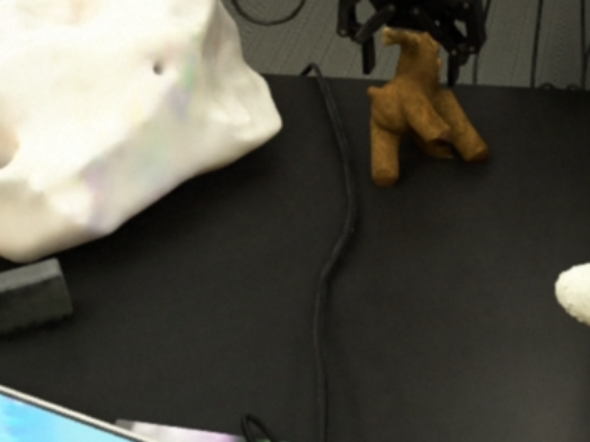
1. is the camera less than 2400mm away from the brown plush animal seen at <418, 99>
yes
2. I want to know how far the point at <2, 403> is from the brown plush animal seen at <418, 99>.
Somewhere around 501mm.
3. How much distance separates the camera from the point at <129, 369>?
Maybe 916mm.
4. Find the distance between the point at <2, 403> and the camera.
The point at <2, 403> sits about 839mm away.
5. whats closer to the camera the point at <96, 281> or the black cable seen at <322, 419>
The black cable seen at <322, 419> is closest.
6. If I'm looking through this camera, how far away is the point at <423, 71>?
It's roughly 1110mm from the lens.
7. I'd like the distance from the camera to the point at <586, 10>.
I'd estimate 2764mm.
